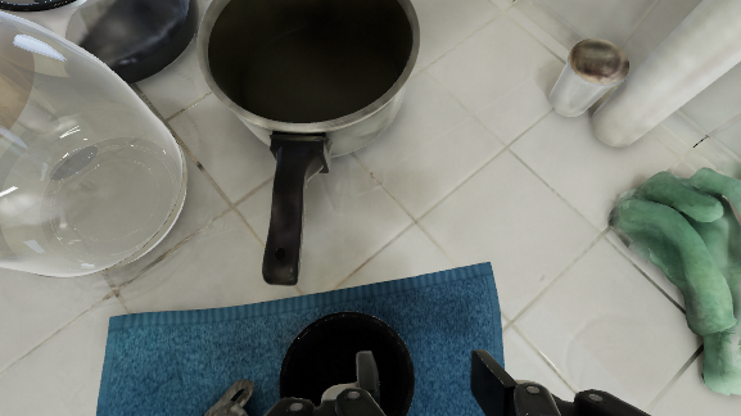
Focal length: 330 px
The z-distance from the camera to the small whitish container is 28.6 centimeters.
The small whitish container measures 4.3 centimeters across.
